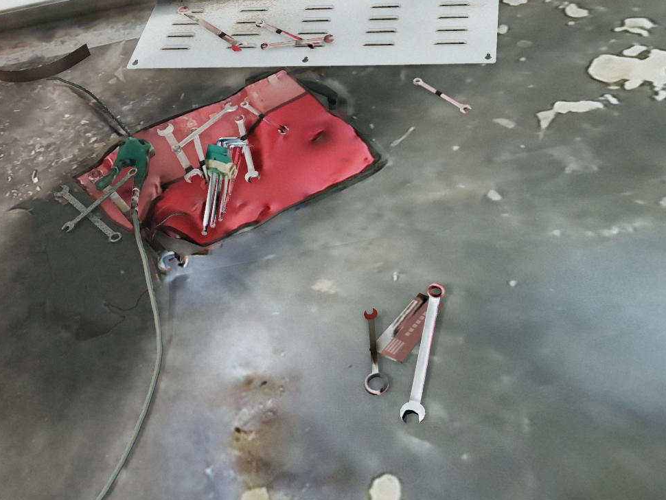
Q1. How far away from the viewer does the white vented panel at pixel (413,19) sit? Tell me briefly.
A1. Looks like 1.75 m.

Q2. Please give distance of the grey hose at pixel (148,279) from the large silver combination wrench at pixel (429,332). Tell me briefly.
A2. Roughly 0.41 m in a straight line.

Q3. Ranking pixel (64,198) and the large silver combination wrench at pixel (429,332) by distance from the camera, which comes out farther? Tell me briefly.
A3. That would be pixel (64,198).

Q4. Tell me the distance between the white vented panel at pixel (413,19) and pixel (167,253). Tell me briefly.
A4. Estimated: 0.68 m.

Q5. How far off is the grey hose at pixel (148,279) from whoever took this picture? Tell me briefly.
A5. About 1.35 m from the camera.

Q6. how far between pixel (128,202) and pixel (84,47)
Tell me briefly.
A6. Somewhere around 0.44 m.

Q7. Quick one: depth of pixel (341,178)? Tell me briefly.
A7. Maybe 1.48 m.

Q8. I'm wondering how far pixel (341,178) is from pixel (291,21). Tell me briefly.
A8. Around 0.46 m, point to point.

